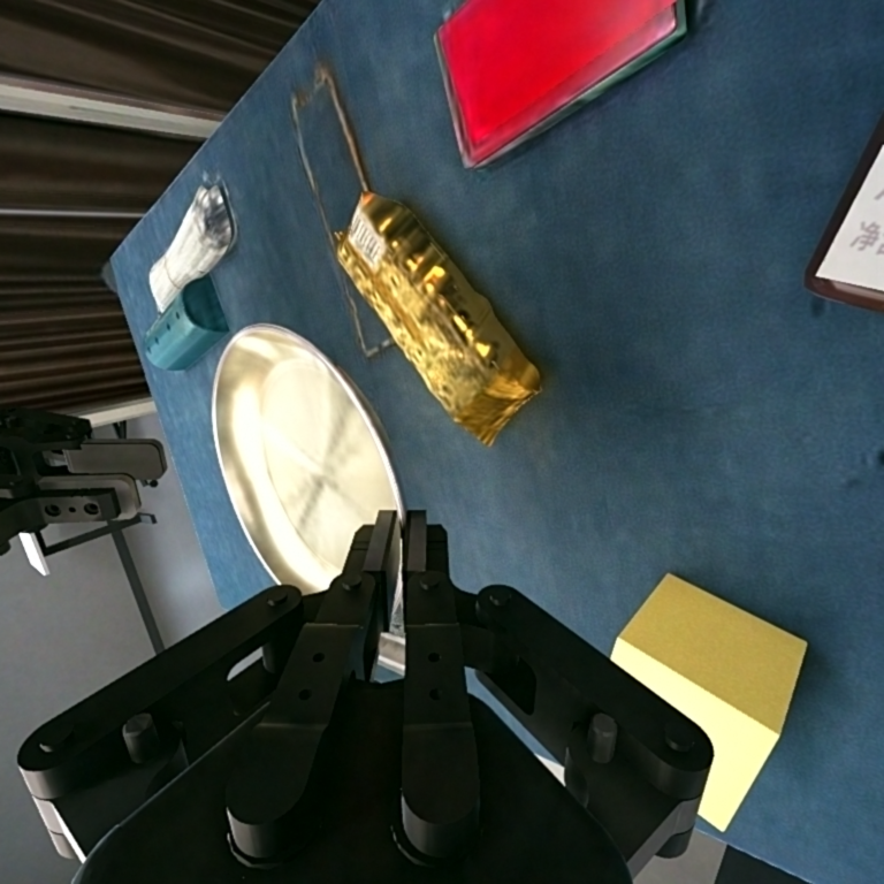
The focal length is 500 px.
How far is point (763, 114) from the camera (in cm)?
20.3
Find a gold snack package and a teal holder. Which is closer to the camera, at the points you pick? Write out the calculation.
Gold snack package: at (437, 290), depth ≈ 29.8 cm
Teal holder: at (183, 345), depth ≈ 59.2 cm
Depths: 29.8 < 59.2
Answer: gold snack package
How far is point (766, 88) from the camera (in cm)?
20.0
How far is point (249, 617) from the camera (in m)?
0.120
